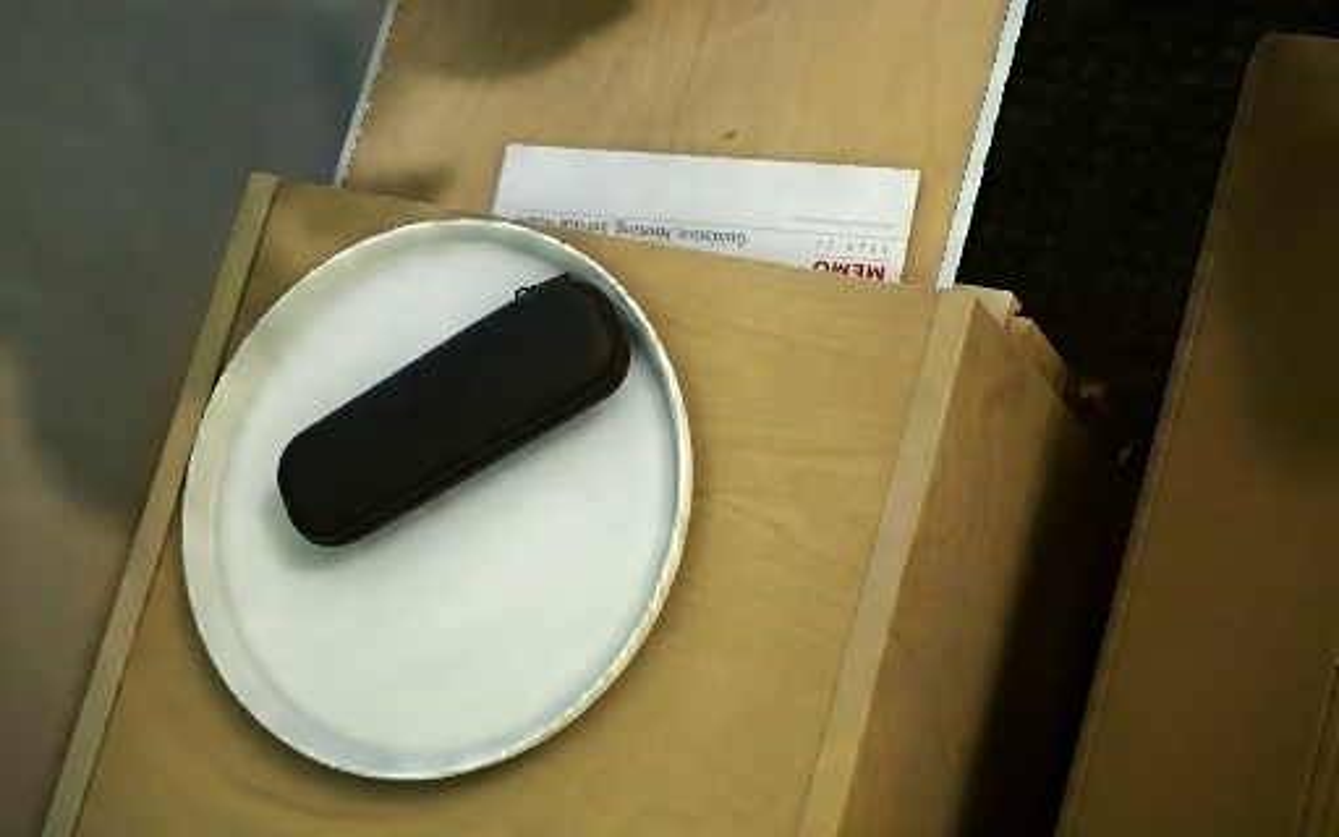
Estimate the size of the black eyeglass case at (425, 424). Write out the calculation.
Actual size: about 18.2 cm
Opposite edges: (285, 509), (616, 311)
Apparent size = sqrt((616 - 285)^2 + (509 - 311)^2) = 386 px
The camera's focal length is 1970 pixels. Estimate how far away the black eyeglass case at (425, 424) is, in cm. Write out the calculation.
Distance = focal length * actual size / apparent size = 1970 * 18.2 / 386 = 92.9 cm
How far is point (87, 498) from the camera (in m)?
1.110
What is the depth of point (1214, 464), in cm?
83.8
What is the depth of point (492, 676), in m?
0.894
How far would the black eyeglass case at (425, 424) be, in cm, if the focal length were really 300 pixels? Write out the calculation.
Distance = focal length * actual size / apparent size = 300 * 18.2 / 386 = 14.1 cm
